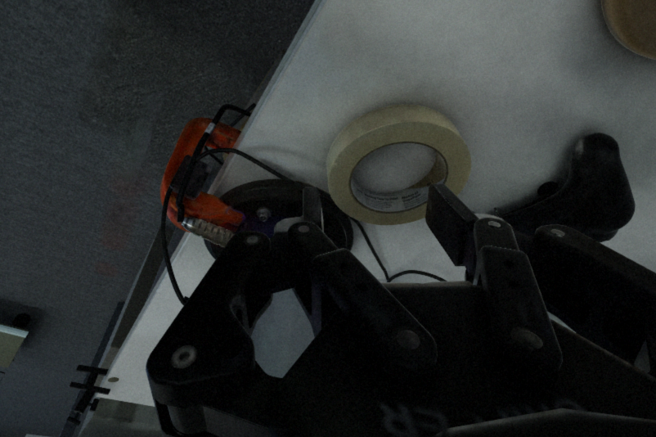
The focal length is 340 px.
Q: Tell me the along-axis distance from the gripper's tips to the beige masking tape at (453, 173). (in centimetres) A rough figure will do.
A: Roughly 10 centimetres ahead of the tips.
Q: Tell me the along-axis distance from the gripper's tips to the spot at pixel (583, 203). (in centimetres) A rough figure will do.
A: Roughly 9 centimetres ahead of the tips.
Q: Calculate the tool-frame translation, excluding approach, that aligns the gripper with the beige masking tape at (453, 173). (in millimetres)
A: It's 92 millimetres to the right and 27 millimetres down.
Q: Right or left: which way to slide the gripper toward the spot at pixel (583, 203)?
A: Right, I think.
